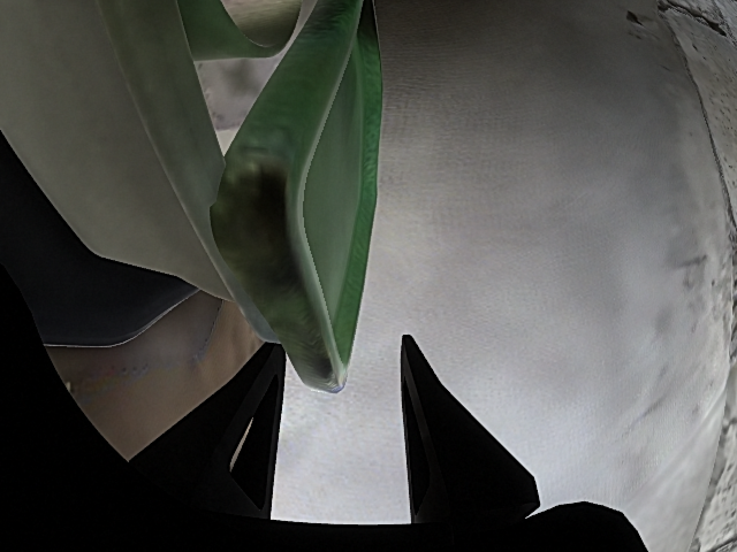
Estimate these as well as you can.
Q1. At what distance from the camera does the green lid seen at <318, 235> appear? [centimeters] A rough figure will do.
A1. 11cm

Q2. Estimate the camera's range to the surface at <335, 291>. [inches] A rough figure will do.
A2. 6in

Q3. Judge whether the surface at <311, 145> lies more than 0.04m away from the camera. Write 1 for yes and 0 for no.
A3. 1

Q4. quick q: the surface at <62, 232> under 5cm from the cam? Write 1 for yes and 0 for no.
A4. 0

